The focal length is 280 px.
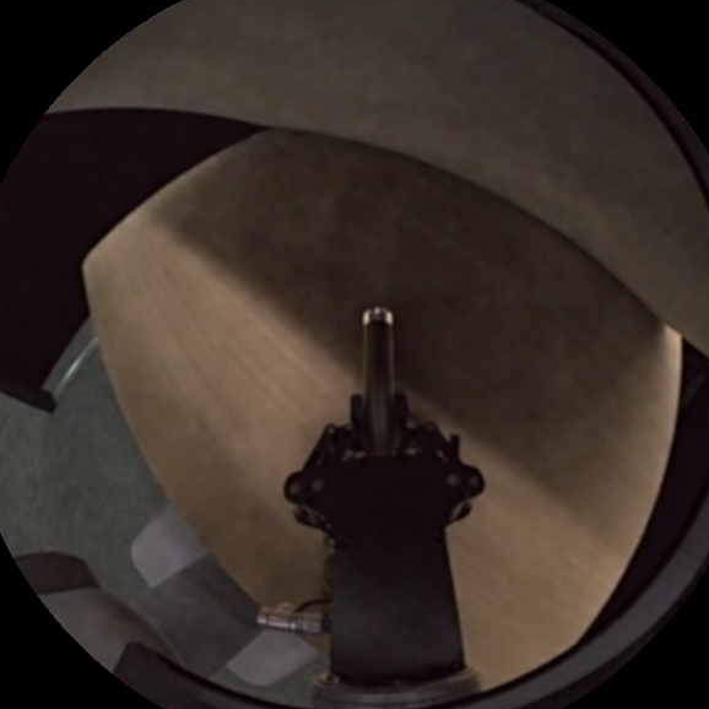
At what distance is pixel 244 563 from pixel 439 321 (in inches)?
9.18

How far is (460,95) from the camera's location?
77 mm

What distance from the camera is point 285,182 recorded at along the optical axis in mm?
305

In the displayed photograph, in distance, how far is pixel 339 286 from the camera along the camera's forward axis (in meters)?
0.229

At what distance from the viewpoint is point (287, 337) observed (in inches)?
8.29

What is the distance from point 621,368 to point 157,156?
1432 millimetres

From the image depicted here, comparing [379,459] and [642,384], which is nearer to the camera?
[379,459]

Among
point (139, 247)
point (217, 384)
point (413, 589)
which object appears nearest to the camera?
point (413, 589)

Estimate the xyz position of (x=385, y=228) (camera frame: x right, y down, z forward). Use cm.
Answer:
(3.1, -12.6, 25.7)

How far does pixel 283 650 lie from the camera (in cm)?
31.4

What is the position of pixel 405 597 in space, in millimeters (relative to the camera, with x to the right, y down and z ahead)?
(16, 82, 67)

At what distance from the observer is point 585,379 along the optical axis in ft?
0.607

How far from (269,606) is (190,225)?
0.399m

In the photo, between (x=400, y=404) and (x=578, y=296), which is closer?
(x=400, y=404)

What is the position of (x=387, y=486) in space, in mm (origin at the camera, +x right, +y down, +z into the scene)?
(14, 56, 109)

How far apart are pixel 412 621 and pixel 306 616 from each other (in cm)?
3.8

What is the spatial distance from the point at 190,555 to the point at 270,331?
547 millimetres

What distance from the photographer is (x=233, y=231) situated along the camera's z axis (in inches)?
10.58

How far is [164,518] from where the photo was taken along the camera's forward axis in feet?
1.409

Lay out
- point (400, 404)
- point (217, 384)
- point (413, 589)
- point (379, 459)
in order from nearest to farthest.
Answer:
1. point (413, 589)
2. point (379, 459)
3. point (400, 404)
4. point (217, 384)

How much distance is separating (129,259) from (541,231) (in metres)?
0.529

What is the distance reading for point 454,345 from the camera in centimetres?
20.3
